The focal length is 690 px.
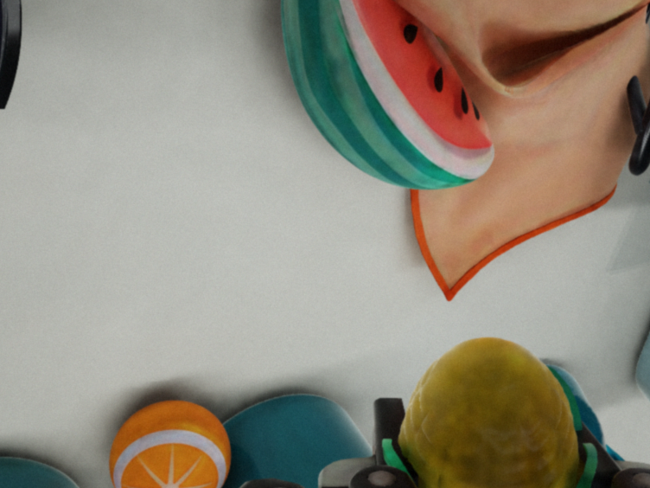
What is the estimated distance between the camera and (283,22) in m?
0.25

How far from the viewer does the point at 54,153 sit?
0.26 m

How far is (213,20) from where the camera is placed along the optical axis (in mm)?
260

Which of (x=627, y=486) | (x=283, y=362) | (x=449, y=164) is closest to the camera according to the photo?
(x=627, y=486)

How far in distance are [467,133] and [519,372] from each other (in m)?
0.18

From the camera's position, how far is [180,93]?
0.885ft

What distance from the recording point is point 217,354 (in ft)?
1.15

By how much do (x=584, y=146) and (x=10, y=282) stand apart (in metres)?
0.28

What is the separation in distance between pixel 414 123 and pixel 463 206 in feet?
0.36

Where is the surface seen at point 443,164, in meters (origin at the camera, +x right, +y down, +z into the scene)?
(0.049, -0.032, 0.282)

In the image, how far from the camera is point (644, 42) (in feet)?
1.04

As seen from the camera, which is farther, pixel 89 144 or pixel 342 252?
pixel 342 252

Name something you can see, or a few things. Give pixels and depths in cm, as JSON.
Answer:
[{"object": "watermelon slice toy", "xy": [335, 47], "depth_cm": 24.1}]

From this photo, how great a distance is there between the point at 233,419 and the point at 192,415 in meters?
0.04

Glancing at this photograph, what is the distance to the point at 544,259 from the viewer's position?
0.43 meters

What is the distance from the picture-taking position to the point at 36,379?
0.31 meters

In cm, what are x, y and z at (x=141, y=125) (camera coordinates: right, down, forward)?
(-7.1, -4.6, 27.0)

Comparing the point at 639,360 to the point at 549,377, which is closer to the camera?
the point at 549,377
